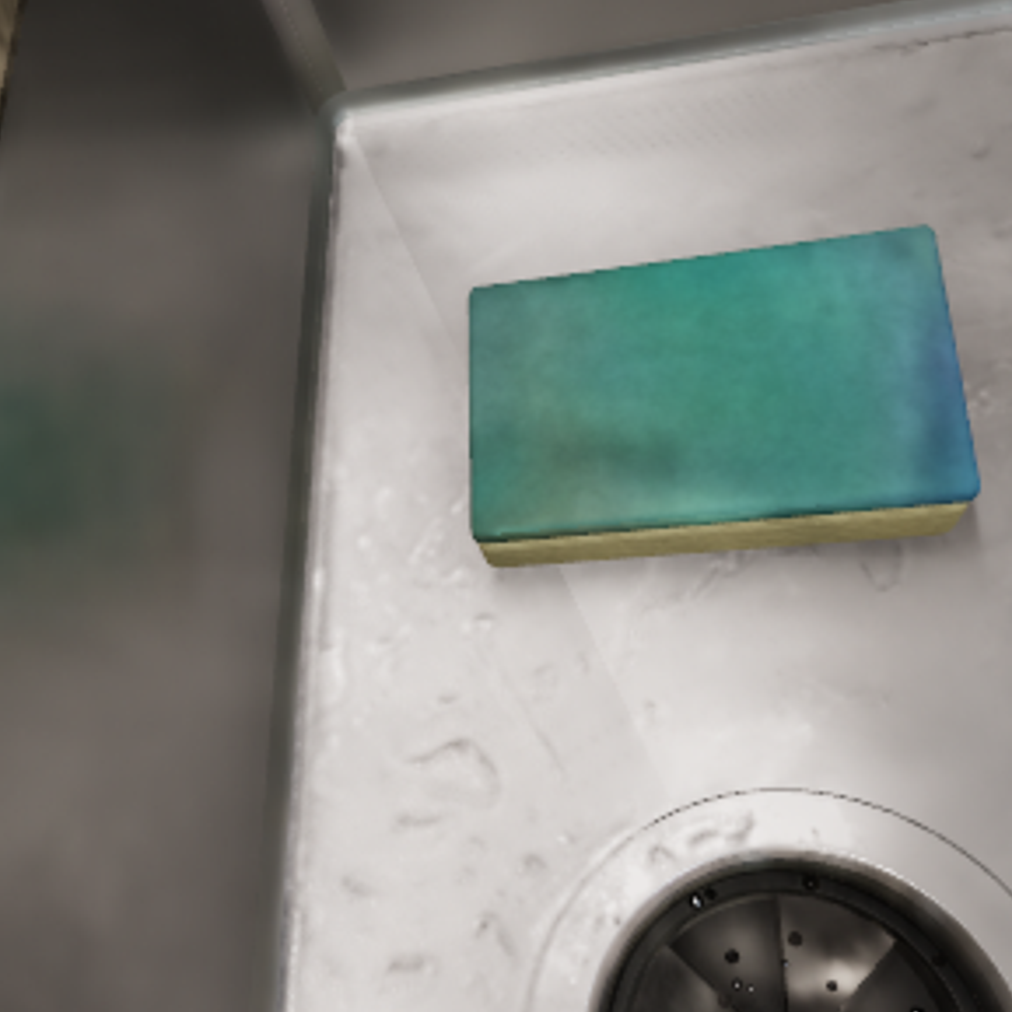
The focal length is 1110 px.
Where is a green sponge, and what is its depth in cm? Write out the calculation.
Location: (572, 400)
Opposite edges: (469, 442), (962, 375)
Apparent size = √((962 - 469)² + (442 - 375)²) = 498 px
Real size ≈ 11.0 cm
Distance from the camera = focal length × real size / apparent size = 1110 × 11.0 / 498 = 24.5 cm
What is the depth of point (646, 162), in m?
0.310
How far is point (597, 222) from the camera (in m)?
0.307
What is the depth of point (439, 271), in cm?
31.3
